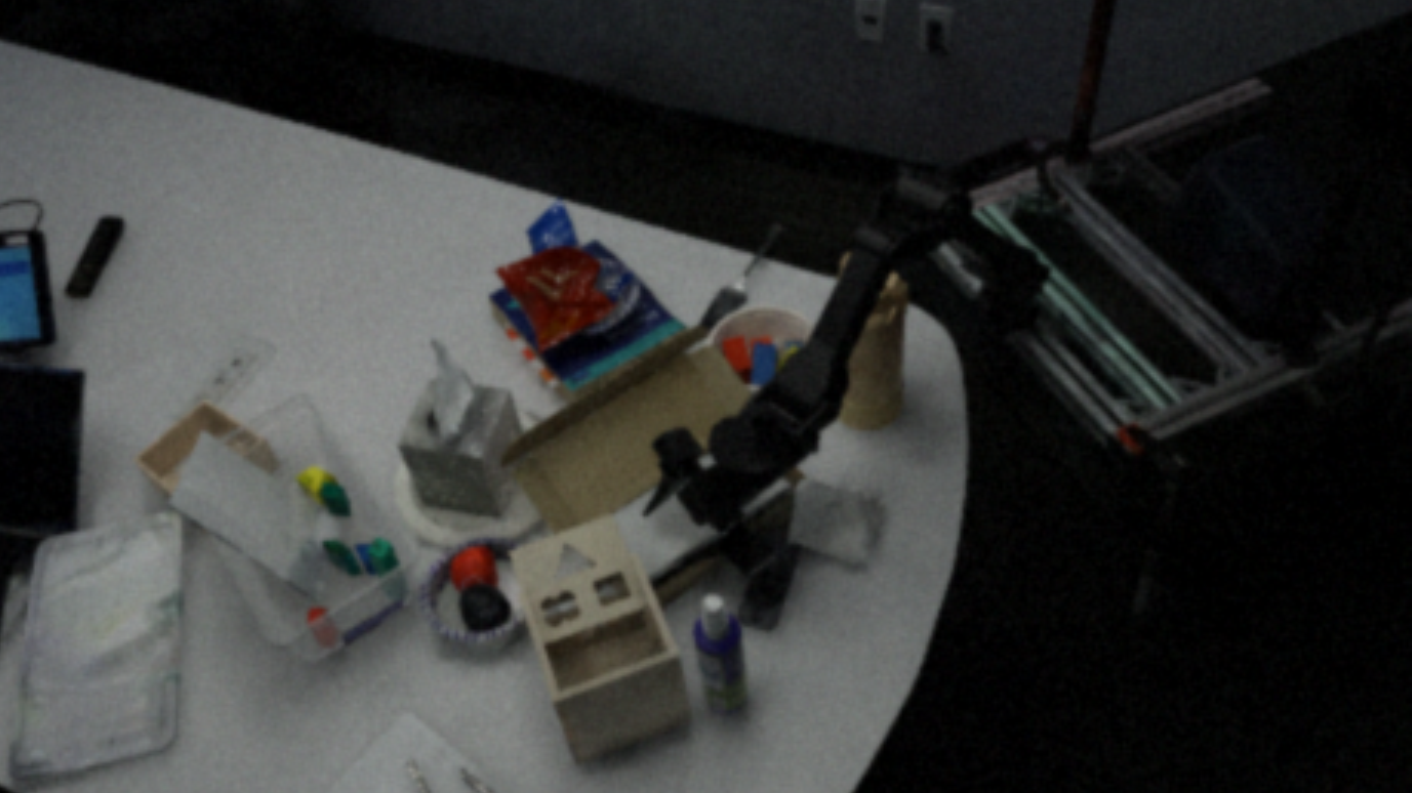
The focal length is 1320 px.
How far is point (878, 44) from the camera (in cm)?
295.4
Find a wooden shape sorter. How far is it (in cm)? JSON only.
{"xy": [595, 686], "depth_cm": 136.0}
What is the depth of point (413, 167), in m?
2.230
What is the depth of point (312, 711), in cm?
154.7
